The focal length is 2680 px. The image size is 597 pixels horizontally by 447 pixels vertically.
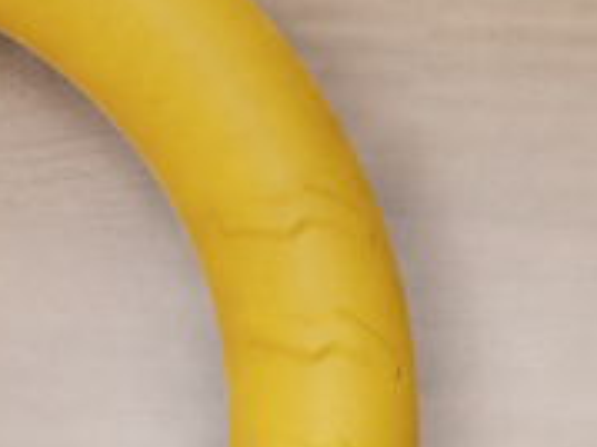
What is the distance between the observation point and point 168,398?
1.879 feet

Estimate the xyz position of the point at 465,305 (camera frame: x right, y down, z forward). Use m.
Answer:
(0.036, 0.018, 0.580)

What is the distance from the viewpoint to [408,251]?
584 mm

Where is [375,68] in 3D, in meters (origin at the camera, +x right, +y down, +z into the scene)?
(0.017, -0.034, 0.599)

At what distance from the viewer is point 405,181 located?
1.934 feet

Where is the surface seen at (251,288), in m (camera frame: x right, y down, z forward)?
(-0.009, 0.013, 0.541)

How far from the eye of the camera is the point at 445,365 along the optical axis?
1.887ft

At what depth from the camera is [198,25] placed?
555 millimetres

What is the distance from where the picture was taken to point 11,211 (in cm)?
58.7

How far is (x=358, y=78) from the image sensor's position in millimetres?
598

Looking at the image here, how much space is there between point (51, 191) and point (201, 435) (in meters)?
0.064

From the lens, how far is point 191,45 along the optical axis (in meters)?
0.554

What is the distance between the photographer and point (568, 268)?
58.3 cm
